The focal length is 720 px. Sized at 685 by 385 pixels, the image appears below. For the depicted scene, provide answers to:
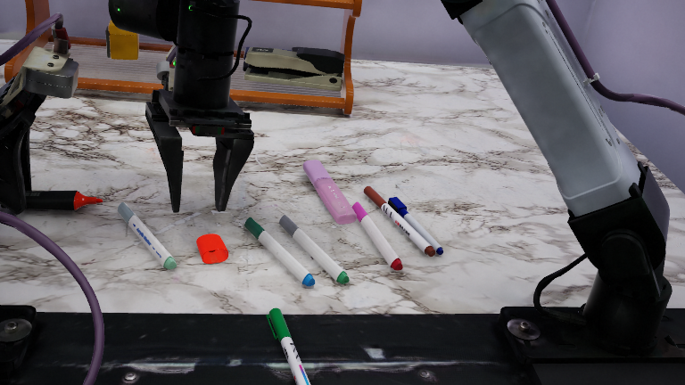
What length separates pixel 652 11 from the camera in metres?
1.157

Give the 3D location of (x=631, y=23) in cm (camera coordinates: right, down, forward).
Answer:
(48.6, -28.4, 121.4)

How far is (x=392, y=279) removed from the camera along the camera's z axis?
73.3 cm

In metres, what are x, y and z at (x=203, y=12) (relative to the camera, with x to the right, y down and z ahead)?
(-0.129, -0.168, 0.672)

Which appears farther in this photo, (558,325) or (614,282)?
(558,325)

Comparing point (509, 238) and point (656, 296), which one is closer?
point (656, 296)

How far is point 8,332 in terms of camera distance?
0.572m

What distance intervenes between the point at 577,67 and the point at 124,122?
2.058ft

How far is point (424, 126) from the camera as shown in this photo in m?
1.073

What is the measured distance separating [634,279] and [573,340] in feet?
0.289

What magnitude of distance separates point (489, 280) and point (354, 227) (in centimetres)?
16.0

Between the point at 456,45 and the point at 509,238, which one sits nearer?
the point at 509,238

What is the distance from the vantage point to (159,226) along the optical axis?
2.527 ft

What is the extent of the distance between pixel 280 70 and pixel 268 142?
173 mm

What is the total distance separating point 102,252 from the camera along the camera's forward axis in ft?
2.362

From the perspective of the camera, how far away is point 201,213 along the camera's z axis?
2.631ft

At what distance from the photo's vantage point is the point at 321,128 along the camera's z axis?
1030 millimetres
